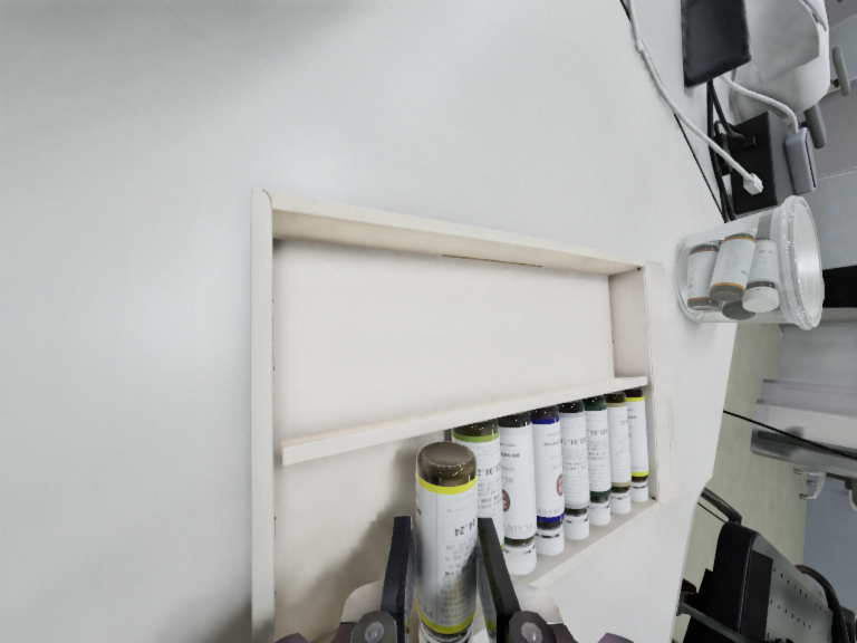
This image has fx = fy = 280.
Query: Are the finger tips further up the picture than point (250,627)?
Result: yes
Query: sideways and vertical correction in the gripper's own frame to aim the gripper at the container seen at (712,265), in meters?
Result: 0.262 m to the right, 0.134 m up
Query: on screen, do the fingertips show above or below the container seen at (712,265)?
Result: below
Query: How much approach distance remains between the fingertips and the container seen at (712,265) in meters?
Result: 0.159 m
